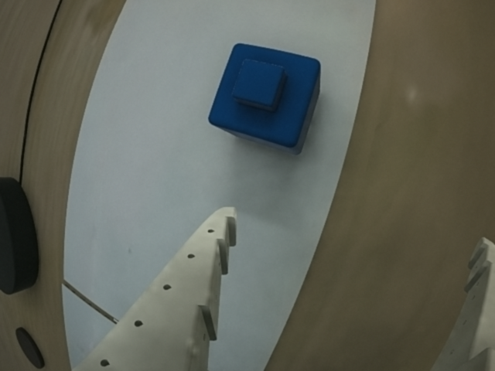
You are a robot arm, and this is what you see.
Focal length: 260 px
[request] By how much should the gripper move forward to bring its tips level with the blue block at (285, 88)? No need to be exact. Tell me briefly.
[reply] Approx. 4 centimetres.
[request] Should the end effector go left or right so it's aligned with the spot at pixel (420, 9)? Tell me briefly.
[reply] Looks like right.
[request] What forward advance puts the fingertips level with the spot at pixel (274, 42)? No need to be exact. Tell me briefly.
[reply] Roughly 11 centimetres ahead of the tips.
